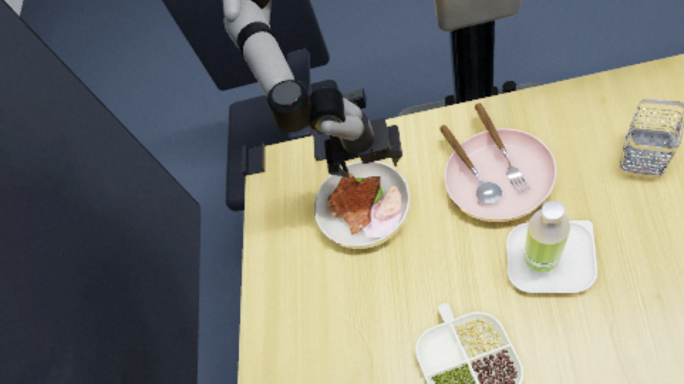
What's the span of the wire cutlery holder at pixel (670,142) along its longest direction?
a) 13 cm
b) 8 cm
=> a) 13 cm
